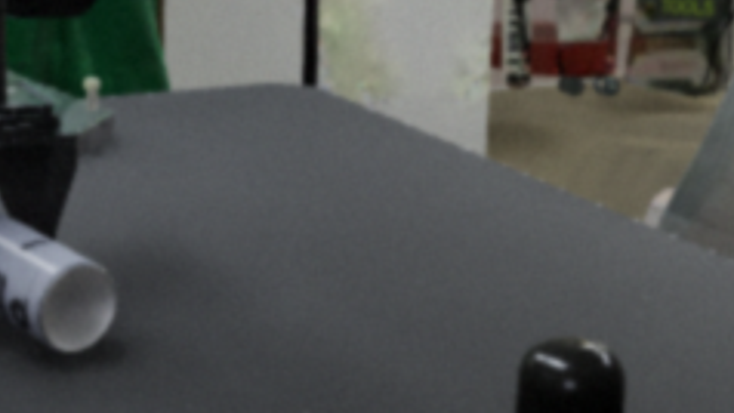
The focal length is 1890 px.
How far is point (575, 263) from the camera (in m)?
1.23
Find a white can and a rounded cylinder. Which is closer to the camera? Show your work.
White can: at (63, 282), depth ≈ 103.2 cm
Rounded cylinder: at (556, 399), depth ≈ 90.9 cm
Depths: 90.9 < 103.2
Closer to the camera: rounded cylinder
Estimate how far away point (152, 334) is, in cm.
109.3
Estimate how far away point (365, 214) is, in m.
1.34
